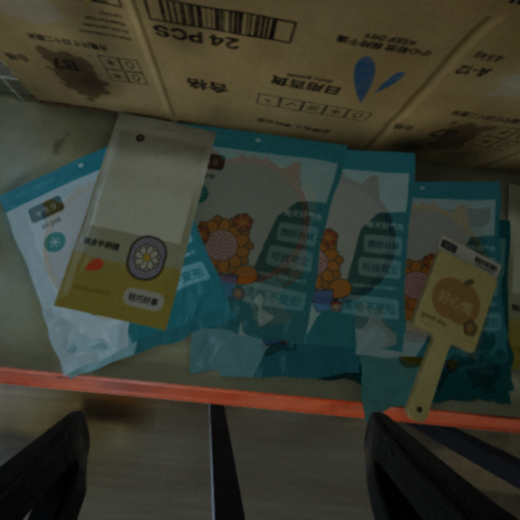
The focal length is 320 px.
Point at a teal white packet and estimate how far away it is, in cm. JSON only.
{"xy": [41, 212], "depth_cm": 35.0}
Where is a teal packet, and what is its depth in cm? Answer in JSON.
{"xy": [385, 390], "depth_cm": 33.8}
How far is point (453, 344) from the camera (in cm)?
34.5
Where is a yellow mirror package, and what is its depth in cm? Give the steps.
Position in the image: (143, 256)
Opposite edges: (110, 317), (160, 120)
Span in the image = sqrt((160 - 110)^2 + (317 - 120)^2) = 203 px
Physical span: about 22.7 cm
Distance from the camera = focal length * physical span / span in the image = 320 * 22.7 / 203 = 35.8 cm
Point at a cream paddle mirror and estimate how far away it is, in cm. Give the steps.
Position in the image: (471, 290)
Opposite edges: (413, 419), (476, 249)
Span in the image = sqrt((476 - 413)^2 + (419 - 249)^2) = 181 px
Physical span: about 19.9 cm
Distance from the camera = focal length * physical span / span in the image = 320 * 19.9 / 181 = 35.2 cm
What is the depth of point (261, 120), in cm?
35.7
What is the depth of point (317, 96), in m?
0.29
